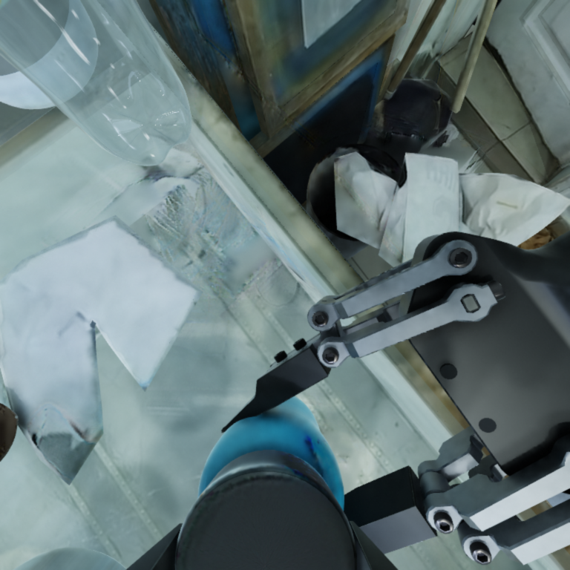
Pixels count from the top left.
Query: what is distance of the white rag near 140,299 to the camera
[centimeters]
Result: 18 centimeters
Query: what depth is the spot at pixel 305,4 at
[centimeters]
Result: 42 centimeters
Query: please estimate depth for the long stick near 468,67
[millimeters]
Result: 642 millimeters
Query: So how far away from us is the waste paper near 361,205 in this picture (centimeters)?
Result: 53 centimeters
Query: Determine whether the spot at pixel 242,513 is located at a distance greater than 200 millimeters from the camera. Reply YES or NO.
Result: NO
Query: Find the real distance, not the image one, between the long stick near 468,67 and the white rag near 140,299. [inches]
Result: 32 inches
